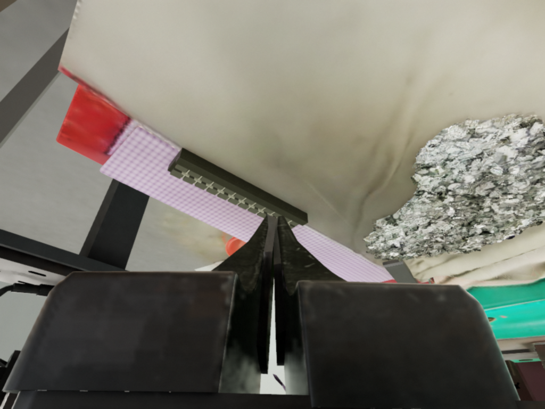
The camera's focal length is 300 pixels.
Camera distance of the dark narrow bar @ (206, 173)? Use a full sentence.
Answer: The estimated depth of the dark narrow bar @ (206, 173) from the camera is 16.2 cm.
Of point (84, 80) and point (367, 205), which is a longer way from the camera? Use a full sentence.
Answer: Of point (84, 80) and point (367, 205), the one with the larger depth is point (367, 205).
Of the two, point (495, 255) and point (302, 116), which one is farther back? Use a full sentence.
Answer: Checking point (495, 255) against point (302, 116), the farther from the camera turns out to be point (495, 255).
Estimate the camera's range to point (339, 172). Use a full sentence.
Answer: The estimated depth of point (339, 172) from the camera is 17.1 cm.
depth of point (492, 116)
Use a full sentence.
Answer: The camera is separated from point (492, 116) by 13.7 cm.
